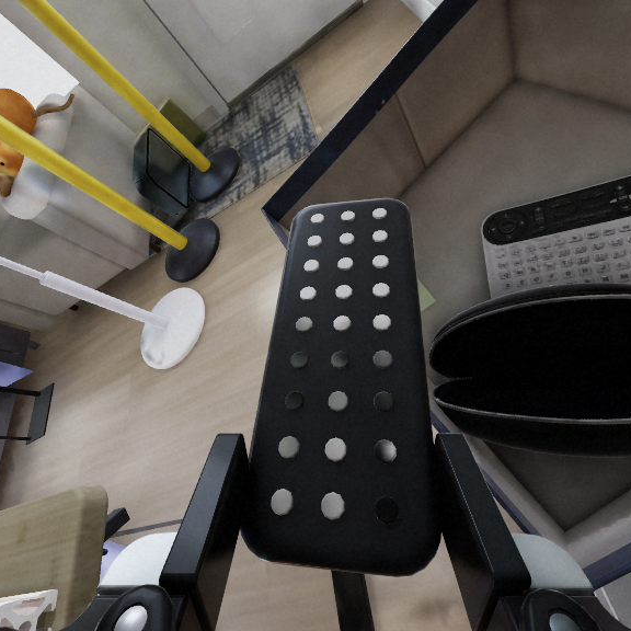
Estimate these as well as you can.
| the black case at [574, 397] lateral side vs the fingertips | right |
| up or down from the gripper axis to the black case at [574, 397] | down |
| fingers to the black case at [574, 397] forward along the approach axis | 10.0 centimeters |
